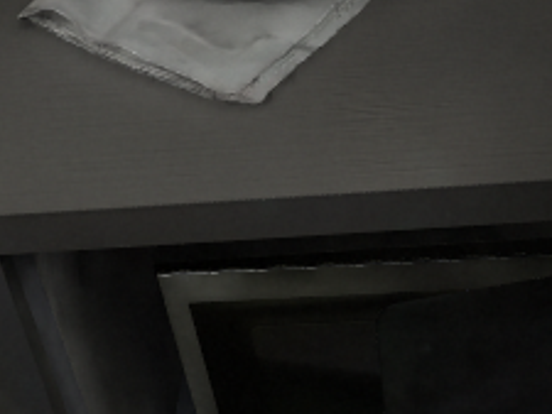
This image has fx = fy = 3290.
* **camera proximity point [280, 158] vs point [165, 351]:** point [280, 158]
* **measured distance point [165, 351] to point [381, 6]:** 0.45 m
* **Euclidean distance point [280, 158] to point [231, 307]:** 0.16 m
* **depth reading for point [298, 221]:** 2.20 m
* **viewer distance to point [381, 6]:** 2.31 m
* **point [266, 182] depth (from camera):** 2.20 m
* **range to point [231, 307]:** 2.34 m
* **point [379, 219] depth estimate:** 2.20 m
